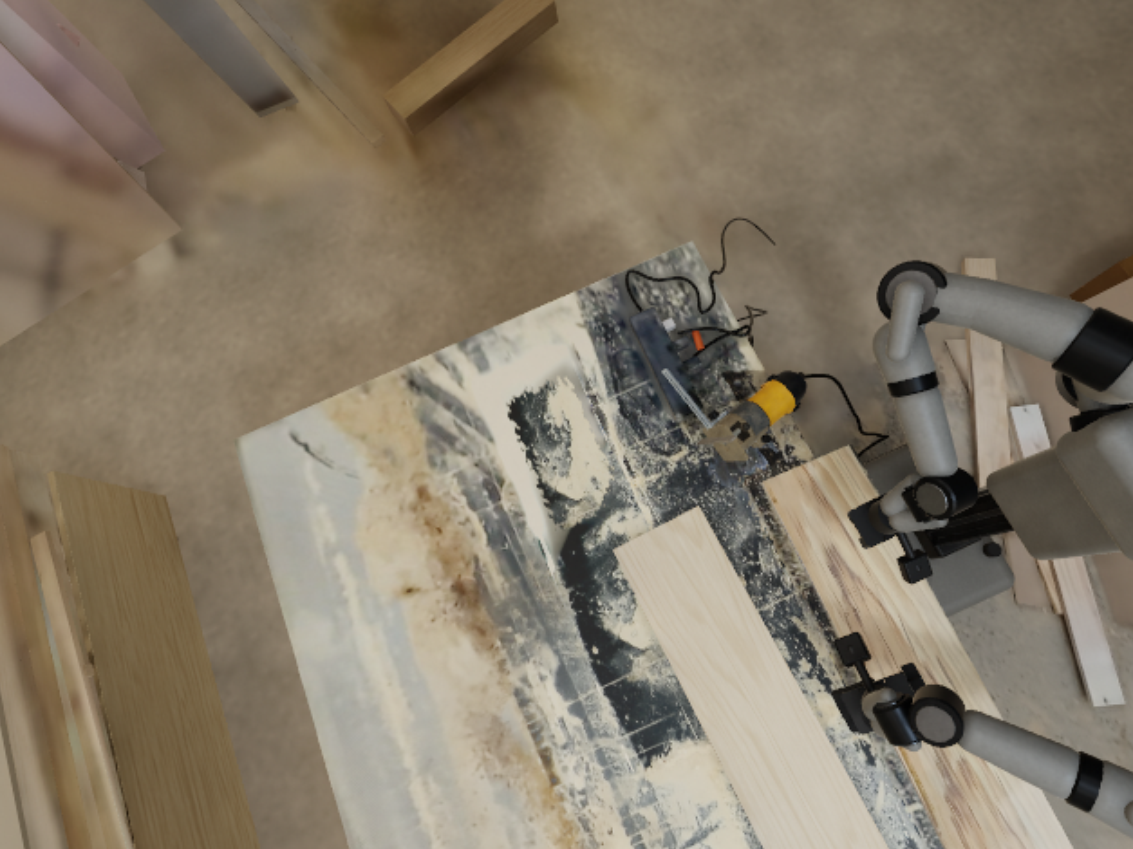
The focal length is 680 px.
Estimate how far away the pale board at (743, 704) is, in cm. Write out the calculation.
Physical size ≈ 18.5 cm
Opposite edges: (703, 727), (794, 677)
Size in the image = sqrt((794 - 703)^2 + (727 - 677)^2) = 104 px
Depth = focal length * physical size / size in the image = 680 * 18.5 / 104 = 121.0 cm
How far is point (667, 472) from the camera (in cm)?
135.4
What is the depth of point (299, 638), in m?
1.352
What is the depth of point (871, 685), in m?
1.033
